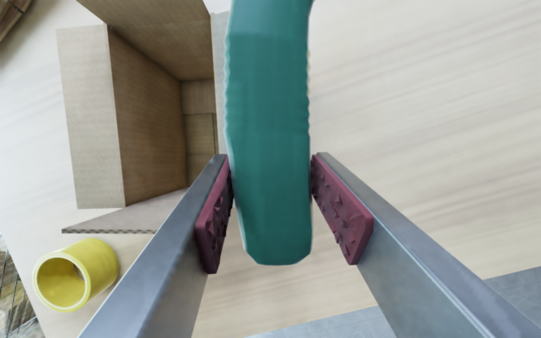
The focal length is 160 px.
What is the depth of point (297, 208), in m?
0.06
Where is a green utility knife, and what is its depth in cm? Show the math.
Pixel: (278, 54)
Edge pixels: (223, 132), (309, 132)
Size in pixels = 309 − 223 = 86 px
Real size ≈ 3.0 cm
Depth = focal length × real size ÷ size in pixels = 160 × 3.0 ÷ 86 = 5.6 cm
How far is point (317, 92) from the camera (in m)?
0.23
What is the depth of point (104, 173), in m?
0.15
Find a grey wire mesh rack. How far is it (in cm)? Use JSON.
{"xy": [30, 326], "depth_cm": 70.4}
